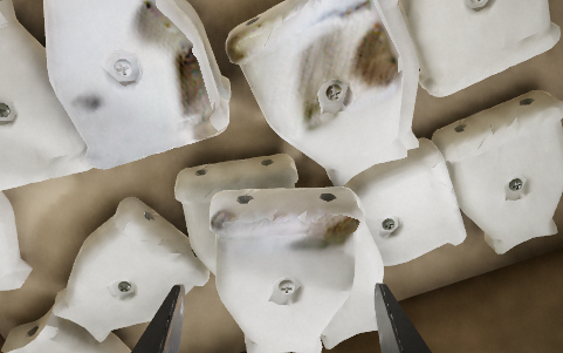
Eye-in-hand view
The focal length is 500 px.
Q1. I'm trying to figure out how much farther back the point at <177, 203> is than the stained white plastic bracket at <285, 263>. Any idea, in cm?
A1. ~4.3 cm.

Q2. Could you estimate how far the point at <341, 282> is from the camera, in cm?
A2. ~12.3 cm.

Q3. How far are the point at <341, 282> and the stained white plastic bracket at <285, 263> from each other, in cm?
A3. ~1.5 cm.

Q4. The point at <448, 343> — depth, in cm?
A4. ~16.7 cm.

